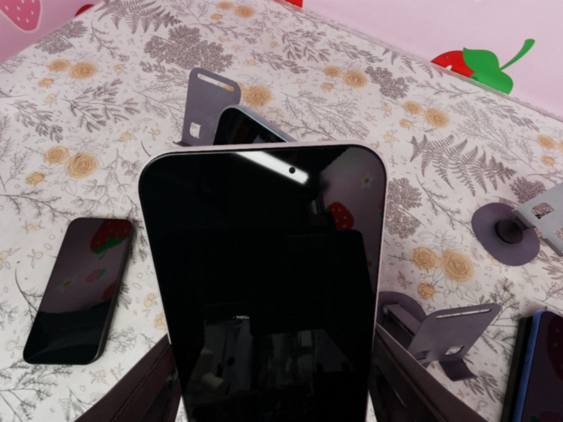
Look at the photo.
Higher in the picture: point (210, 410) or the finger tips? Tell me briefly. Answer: In the picture, the finger tips appear higher than point (210, 410).
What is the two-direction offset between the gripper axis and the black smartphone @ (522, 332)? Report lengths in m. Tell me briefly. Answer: You'd move 0.268 m right and 0.145 m down.
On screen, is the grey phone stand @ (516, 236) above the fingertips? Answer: Yes.
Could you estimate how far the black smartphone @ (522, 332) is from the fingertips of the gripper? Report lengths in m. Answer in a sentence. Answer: The separation between the fingertips and the black smartphone @ (522, 332) measures 0.323 m.
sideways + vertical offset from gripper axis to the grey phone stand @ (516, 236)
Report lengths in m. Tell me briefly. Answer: Shift 0.307 m right and 0.073 m down.
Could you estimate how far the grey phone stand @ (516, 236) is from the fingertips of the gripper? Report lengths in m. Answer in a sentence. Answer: The separation between the fingertips and the grey phone stand @ (516, 236) measures 0.367 m.
